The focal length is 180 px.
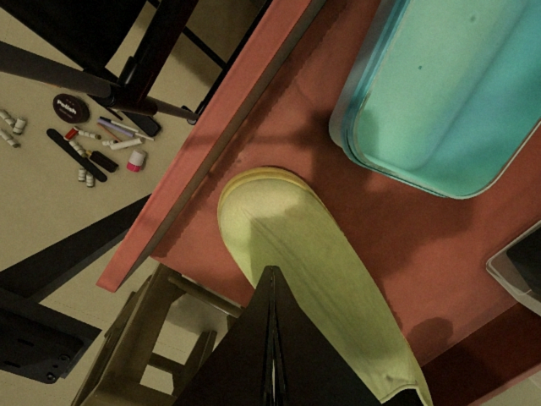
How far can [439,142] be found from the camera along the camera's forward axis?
164mm

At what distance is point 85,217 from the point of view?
59.6 centimetres

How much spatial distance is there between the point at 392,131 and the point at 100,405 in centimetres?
57.1

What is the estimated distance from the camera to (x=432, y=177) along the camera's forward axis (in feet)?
0.508

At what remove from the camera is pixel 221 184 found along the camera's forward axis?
170mm

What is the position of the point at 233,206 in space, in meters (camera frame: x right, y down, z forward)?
(-0.025, 0.003, 0.127)

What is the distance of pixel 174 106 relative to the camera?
9.56 inches

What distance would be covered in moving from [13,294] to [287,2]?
345mm

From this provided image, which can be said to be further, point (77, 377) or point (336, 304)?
point (77, 377)

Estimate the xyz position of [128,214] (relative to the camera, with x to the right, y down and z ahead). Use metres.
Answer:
(-0.299, 0.024, 0.389)

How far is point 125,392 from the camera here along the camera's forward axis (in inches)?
12.48

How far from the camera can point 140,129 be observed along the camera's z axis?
520mm

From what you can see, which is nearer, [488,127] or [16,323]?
[488,127]

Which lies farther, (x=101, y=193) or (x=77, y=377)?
(x=77, y=377)

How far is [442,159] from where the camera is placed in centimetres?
15.8

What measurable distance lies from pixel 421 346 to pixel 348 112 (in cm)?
34.8

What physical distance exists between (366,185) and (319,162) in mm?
53
